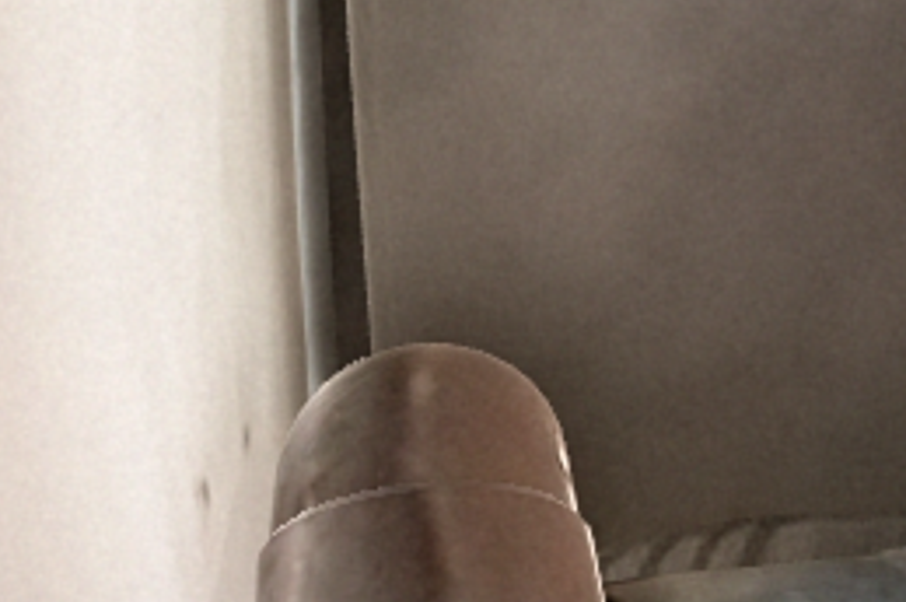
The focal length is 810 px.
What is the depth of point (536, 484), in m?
0.077
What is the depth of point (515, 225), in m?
0.127
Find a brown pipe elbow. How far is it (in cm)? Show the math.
Position in the image: (414, 470)
Edge pixels: (258, 549), (593, 549)
Size in pixels = 593 - 258 = 335 px
Physical size ≈ 3.2 cm
Distance from the camera = focal length × physical size / size in pixels = 810 × 3.2 / 335 = 7.7 cm
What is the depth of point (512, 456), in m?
0.078
